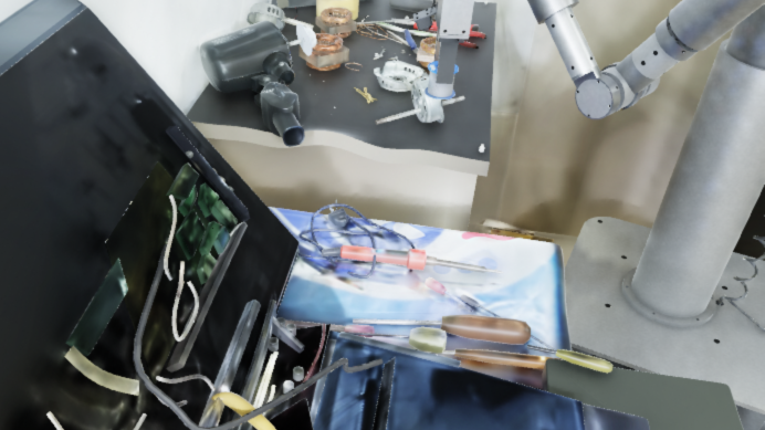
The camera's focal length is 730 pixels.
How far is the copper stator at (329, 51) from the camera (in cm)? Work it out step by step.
Physical size: about 9.9 cm
Opposite edges: (299, 51), (349, 51)
Size in pixels = 349 - 299 = 50 px
Distance = focal length * physical size / size in pixels = 730 * 9.9 / 50 = 144.5 cm
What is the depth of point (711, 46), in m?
1.822
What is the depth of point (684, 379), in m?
0.854
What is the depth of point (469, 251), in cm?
106.4
